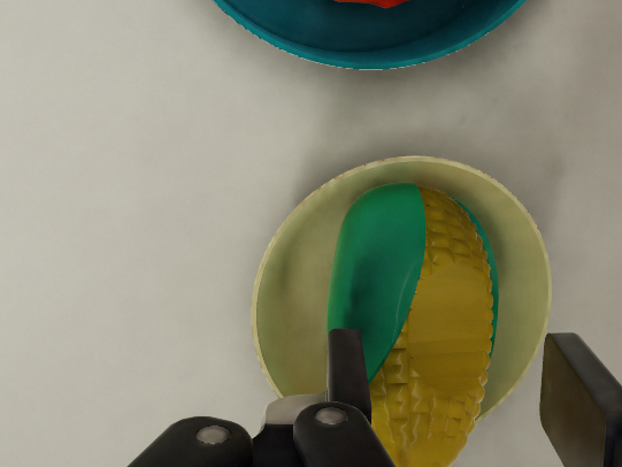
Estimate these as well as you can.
Question: quick q: the spot at [461, 29] under 9 cm from the cam? Answer yes or no.
Answer: No

Question: Find the depth of the spot at [269, 183].
Answer: ~22.6 cm

Question: So is the spot at [140, 359] further from the camera than 10 cm, would you say? Answer yes or no.
Answer: Yes

Question: Let me know the depth of the spot at [93, 404].
Answer: ~23.3 cm

Question: I'd like the distance from the camera to the spot at [567, 267].
Answer: ~25.2 cm

Question: From the camera, how far is the spot at [539, 289]?
Answer: ~21.4 cm

